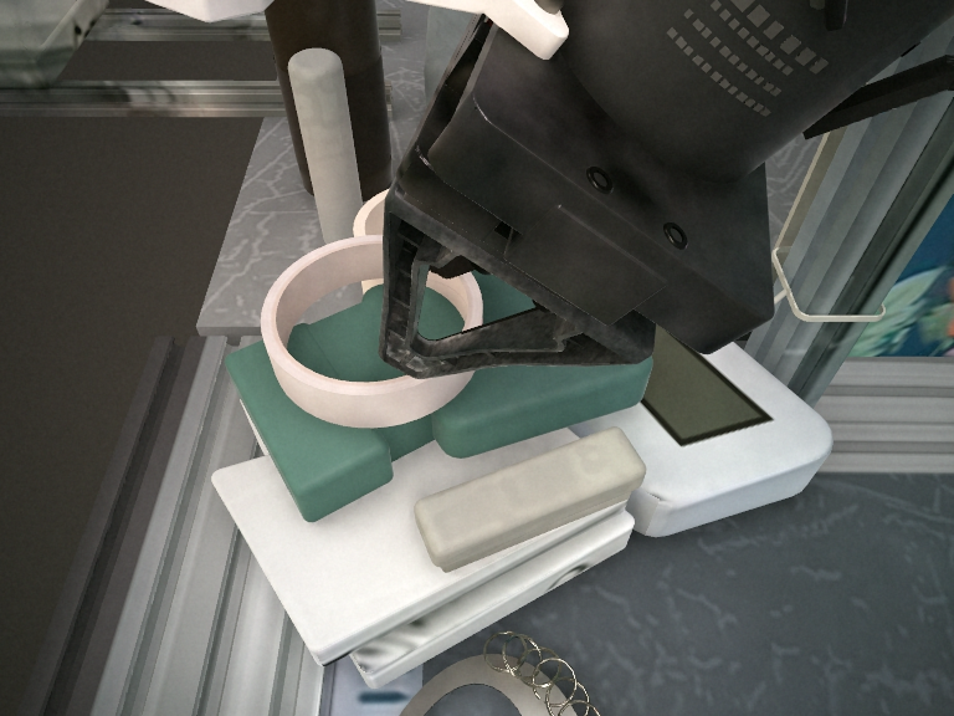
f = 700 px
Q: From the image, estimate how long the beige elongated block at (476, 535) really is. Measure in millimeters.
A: Around 87 millimeters
